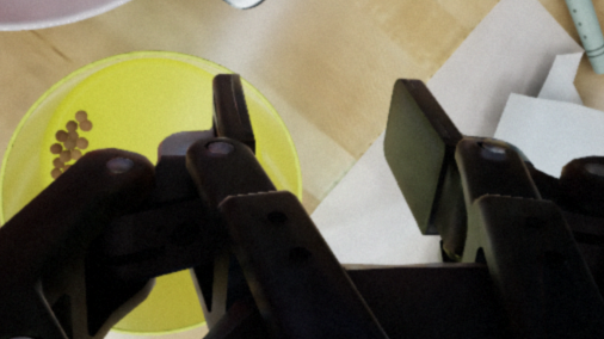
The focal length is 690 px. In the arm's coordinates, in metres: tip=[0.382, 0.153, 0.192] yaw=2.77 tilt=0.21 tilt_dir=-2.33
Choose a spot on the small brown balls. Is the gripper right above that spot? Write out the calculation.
Small brown balls: pixel (68, 143)
Going straight down, the gripper lands at: (239, 37)
Offset right in the image ~ -0.075 m
Offset up in the image ~ -0.046 m
Image right, in the arm's axes = (cos(yaw), sin(yaw)) = (cos(2.77), sin(2.77)) = (-0.932, 0.363)
Image up, in the arm's axes = (-sin(yaw), cos(yaw)) = (-0.363, -0.932)
Move = offset right * image right + offset up * image up = -0.075 * (-0.932, 0.363) + (-0.046) * (-0.363, -0.932) = (0.087, 0.016) m
New position = tip + move = (0.382, 0.153) + (0.087, 0.016) = (0.469, 0.169) m
Length of the move = sqrt(0.087**2 + 0.016**2) = 0.088 m
Lined up (within 0.02 m)? 0.088 >= 0.02, so no
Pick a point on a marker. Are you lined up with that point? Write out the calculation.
Marker: pixel (580, 5)
Going straight down, the gripper lands at: (239, 37)
Offset right in the image ~ 0.155 m
Offset up in the image ~ 0.018 m
Image right, in the arm's axes = (cos(yaw), sin(yaw)) = (cos(2.77), sin(2.77)) = (-0.932, 0.363)
Image up, in the arm's axes = (-sin(yaw), cos(yaw)) = (-0.363, -0.932)
Move = offset right * image right + offset up * image up = 0.155 * (-0.932, 0.363) + 0.018 * (-0.363, -0.932) = (-0.151, 0.039) m
New position = tip + move = (0.382, 0.153) + (-0.151, 0.039) = (0.231, 0.192) m
Length of the move = sqrt((-0.151)**2 + 0.039**2) = 0.156 m
Lined up (within 0.02 m)? 0.156 >= 0.02, so no
